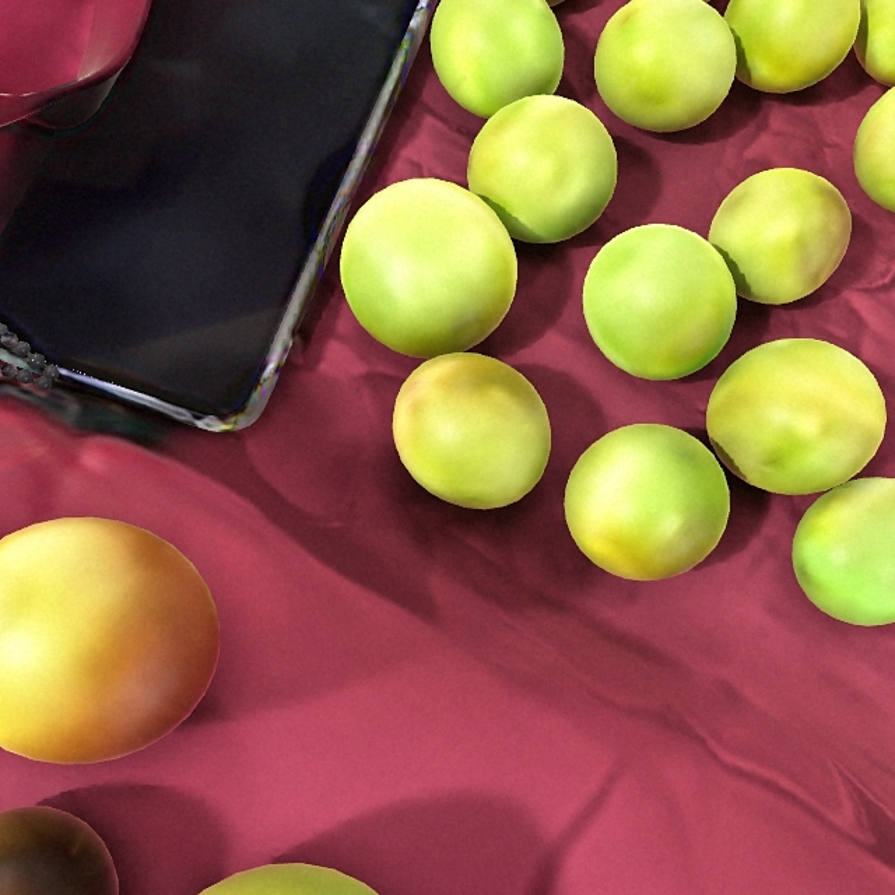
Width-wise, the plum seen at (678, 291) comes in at 3.3 cm.
